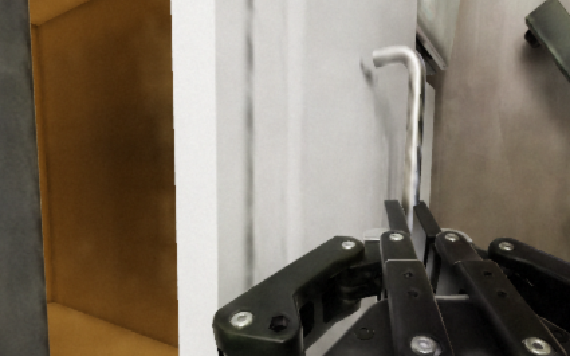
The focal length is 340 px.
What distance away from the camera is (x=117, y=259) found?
41.6 centimetres

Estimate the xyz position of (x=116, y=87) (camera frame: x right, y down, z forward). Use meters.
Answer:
(-0.169, -0.087, 0.419)

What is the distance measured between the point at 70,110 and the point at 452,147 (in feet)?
2.46

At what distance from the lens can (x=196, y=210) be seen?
114 mm

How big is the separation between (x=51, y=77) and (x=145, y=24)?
7.89 inches

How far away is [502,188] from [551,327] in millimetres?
795

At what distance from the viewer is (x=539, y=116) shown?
2.292 feet

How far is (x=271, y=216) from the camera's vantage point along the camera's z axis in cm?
12.6

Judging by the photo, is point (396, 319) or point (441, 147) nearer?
point (396, 319)

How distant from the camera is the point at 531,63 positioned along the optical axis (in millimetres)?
720

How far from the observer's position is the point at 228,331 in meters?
0.08

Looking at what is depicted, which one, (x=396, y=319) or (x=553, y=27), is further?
(x=553, y=27)

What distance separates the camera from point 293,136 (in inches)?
5.40

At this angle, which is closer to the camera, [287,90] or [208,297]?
[208,297]

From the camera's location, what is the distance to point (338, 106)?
0.538 feet

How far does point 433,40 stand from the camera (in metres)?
0.55

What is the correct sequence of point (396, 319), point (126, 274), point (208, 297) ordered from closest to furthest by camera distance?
point (396, 319) → point (208, 297) → point (126, 274)

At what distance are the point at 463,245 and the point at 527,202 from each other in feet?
2.51

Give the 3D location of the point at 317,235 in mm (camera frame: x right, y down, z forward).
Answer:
(15, 27, 149)

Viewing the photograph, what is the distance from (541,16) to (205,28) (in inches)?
31.24

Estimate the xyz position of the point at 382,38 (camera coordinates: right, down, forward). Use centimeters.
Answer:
(5.9, -7.7, 20.3)

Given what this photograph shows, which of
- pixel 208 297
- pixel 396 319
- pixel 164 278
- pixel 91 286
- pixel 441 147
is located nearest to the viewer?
pixel 396 319
